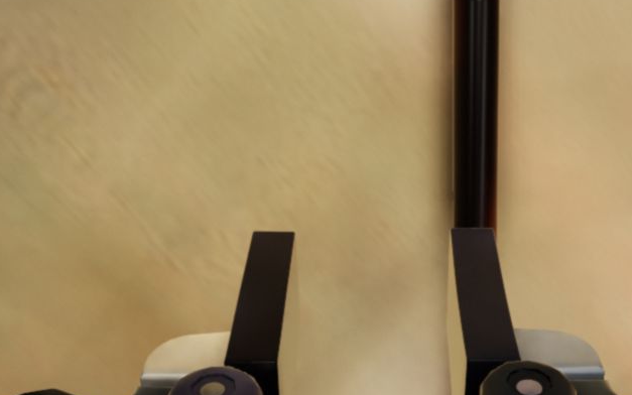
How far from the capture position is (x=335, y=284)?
0.23 m

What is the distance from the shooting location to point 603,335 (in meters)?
0.23

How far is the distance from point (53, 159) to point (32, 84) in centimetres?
1.8

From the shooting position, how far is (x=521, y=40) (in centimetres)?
20.3

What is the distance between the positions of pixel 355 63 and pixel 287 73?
0.050 ft

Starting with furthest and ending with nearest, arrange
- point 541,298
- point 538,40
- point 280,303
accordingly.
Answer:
point 541,298 → point 538,40 → point 280,303

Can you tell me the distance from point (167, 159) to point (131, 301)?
38 millimetres

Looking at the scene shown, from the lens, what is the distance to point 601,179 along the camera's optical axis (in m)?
0.21

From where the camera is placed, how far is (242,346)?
0.425 ft

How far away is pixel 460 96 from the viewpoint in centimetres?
19.9

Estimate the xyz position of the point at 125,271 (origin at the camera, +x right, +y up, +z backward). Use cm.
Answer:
(-4.5, -1.8, -22.6)

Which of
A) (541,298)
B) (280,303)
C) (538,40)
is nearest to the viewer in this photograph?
(280,303)

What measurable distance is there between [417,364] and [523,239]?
4.2cm

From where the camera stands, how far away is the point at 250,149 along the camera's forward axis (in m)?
0.21

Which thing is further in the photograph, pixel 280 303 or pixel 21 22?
pixel 21 22

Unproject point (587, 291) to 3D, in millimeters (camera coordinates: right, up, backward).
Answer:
(66, -23, -223)

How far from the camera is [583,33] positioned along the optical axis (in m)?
0.20

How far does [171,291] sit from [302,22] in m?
0.07

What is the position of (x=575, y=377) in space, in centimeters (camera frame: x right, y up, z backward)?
(3.5, -2.5, -12.6)

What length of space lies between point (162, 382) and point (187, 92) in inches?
3.72

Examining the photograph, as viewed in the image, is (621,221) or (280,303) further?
(621,221)

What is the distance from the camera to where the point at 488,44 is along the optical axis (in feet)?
0.64
